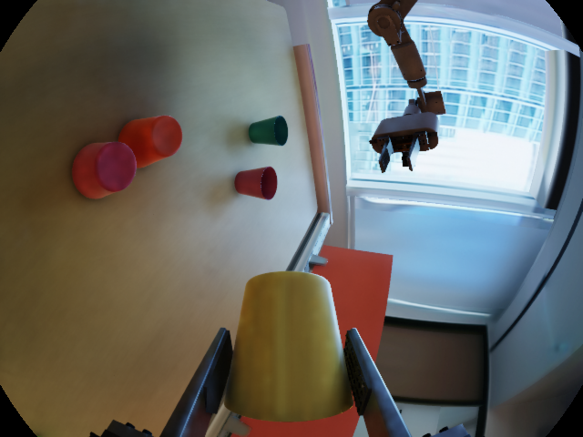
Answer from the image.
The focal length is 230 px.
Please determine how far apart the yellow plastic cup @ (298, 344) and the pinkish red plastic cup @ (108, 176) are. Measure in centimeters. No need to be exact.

24 cm

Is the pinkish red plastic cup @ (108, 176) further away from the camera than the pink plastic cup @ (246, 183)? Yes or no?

No

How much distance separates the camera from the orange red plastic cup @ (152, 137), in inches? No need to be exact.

9 in

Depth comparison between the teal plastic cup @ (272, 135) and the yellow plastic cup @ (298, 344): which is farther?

The teal plastic cup

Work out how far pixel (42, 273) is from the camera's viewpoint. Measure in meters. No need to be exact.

0.16 m

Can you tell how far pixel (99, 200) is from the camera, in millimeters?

239 mm

